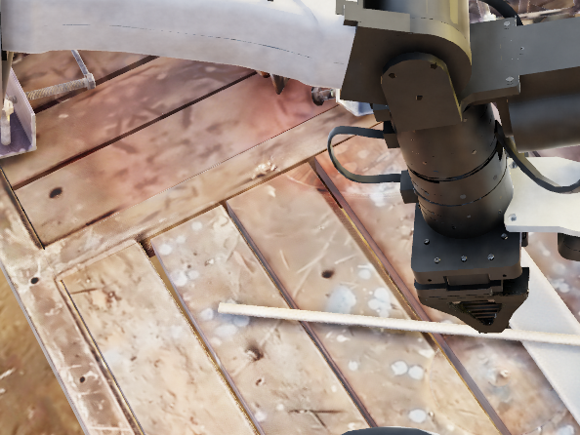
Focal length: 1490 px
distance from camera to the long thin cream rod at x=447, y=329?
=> 107.0 cm
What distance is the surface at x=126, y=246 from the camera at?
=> 115.9 cm
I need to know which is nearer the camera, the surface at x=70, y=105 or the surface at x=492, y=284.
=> the surface at x=492, y=284
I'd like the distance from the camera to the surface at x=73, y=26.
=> 76.4 cm
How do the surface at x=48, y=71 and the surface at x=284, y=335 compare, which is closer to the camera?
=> the surface at x=284, y=335
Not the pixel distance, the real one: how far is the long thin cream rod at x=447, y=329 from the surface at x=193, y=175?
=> 25.5 cm
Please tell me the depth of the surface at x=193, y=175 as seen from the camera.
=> 119.7 cm
